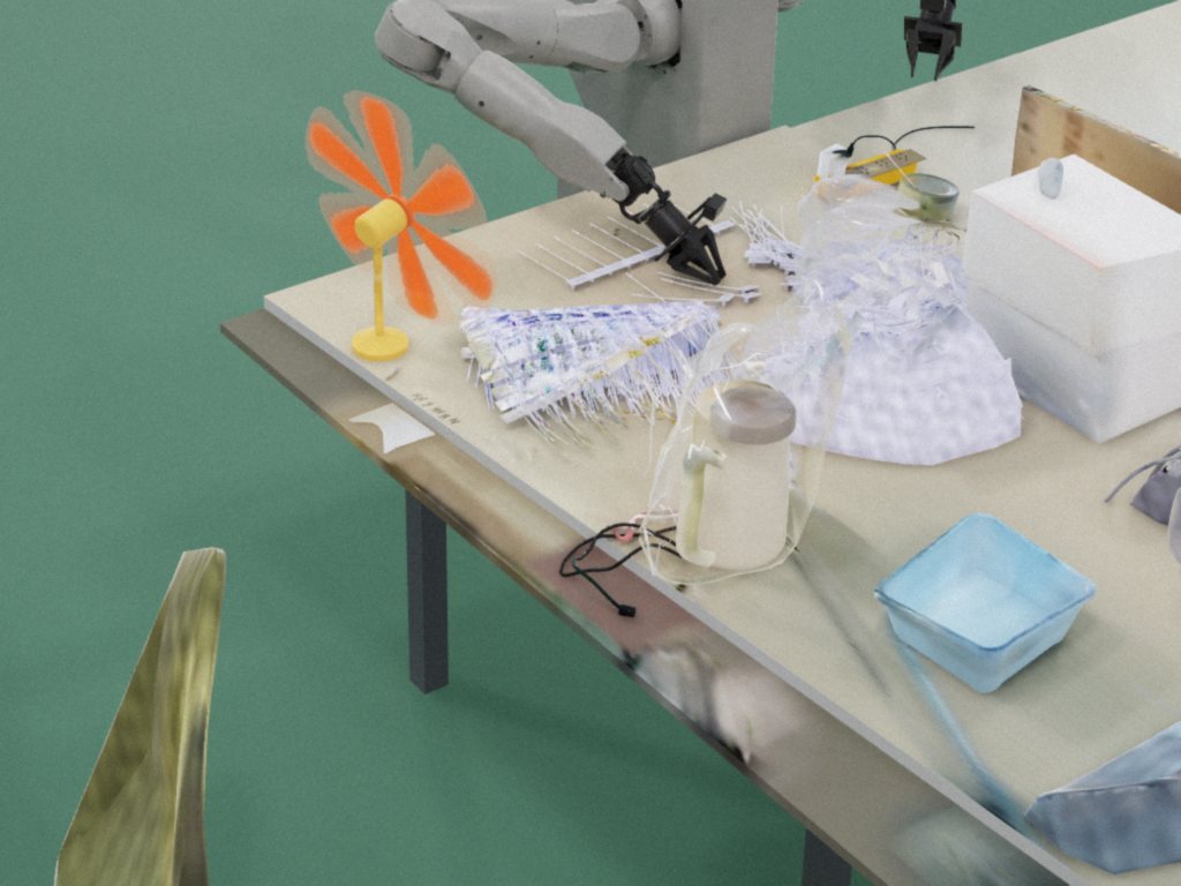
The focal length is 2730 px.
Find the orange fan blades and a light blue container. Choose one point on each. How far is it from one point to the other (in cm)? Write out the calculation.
Orange fan blades: at (444, 187), depth ≈ 403.6 cm
Light blue container: at (997, 622), depth ≈ 372.1 cm
Offset across the image ≈ 98.9 cm
Depth offset = 403.6 - 372.1 = 31.5 cm
Distance = √(offset across the image² + depth offset²) = √(98.9² + 31.5²) = 103.8 cm
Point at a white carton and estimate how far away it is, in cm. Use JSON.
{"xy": [1118, 297], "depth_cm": 402.2}
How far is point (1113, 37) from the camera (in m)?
5.348
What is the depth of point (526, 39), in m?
4.629
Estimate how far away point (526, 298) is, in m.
4.451
